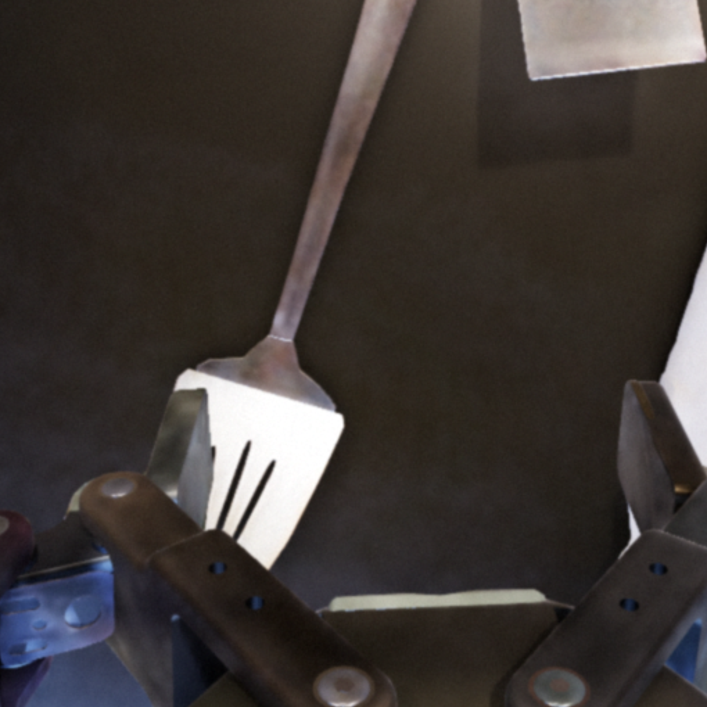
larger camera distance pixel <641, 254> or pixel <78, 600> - pixel <641, 254>
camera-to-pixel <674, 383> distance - 14.0 inches
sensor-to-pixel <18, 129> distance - 14.2 inches
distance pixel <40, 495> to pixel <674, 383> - 8.8 inches
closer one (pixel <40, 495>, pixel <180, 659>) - pixel <180, 659>
